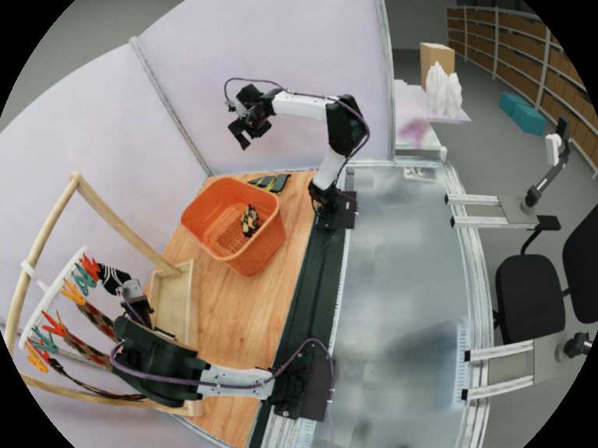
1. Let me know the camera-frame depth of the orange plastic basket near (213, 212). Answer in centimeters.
I'd estimate 89.1 cm.
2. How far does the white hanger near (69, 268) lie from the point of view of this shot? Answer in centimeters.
26.2 cm from the camera.
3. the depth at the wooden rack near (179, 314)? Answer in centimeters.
The depth is 68.5 cm.
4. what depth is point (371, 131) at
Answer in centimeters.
83.0 cm or so.
